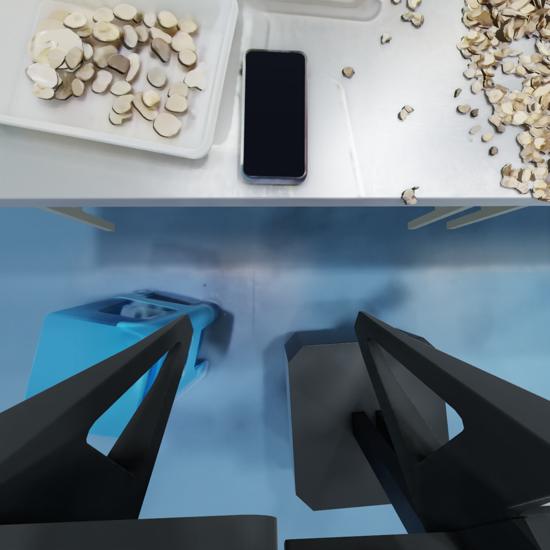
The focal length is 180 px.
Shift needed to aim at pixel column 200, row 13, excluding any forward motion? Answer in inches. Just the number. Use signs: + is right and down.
[-3.3, -9.3]

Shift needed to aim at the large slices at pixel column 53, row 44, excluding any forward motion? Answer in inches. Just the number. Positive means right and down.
[-9.9, -7.8]

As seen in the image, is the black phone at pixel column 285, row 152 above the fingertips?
yes

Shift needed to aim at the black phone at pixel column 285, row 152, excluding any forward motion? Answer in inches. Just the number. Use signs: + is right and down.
[+0.7, -3.6]

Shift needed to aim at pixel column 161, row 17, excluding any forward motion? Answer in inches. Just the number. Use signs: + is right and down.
[-5.1, -9.1]

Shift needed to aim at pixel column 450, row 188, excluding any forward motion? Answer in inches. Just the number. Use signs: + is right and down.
[+9.0, -2.1]

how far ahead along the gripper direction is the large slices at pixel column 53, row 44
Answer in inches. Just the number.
9.8

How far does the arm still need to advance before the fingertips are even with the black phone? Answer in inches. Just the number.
7.1

